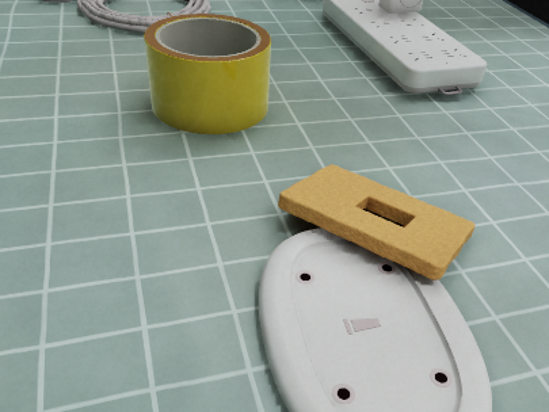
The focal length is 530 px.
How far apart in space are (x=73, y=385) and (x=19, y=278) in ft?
0.27

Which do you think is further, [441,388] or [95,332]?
[95,332]

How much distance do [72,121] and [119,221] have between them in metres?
0.14

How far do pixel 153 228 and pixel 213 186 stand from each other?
0.192 feet

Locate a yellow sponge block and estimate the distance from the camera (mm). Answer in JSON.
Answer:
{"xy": [418, 247], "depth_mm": 307}

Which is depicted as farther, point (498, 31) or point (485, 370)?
point (498, 31)

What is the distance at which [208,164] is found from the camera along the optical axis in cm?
40.4

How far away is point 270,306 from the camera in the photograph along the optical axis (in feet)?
0.93

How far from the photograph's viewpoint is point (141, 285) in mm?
305

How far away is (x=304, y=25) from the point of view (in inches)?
25.41

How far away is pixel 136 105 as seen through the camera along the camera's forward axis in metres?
0.47

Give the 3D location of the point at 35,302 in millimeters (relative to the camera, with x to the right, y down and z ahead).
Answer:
(-127, 52, 291)

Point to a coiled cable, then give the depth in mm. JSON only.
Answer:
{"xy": [95, 3], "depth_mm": 631}

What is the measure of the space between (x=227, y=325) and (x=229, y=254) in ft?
0.18

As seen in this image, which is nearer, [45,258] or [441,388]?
[441,388]

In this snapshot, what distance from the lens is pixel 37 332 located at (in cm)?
27.6

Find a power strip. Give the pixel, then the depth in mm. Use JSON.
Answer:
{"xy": [422, 69], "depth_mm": 497}

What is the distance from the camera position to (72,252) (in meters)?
0.32

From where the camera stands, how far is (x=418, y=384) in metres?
0.25

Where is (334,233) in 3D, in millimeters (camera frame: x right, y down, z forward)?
(37, 17, 325)

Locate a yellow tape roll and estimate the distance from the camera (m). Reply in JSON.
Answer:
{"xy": [204, 95], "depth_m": 0.415}
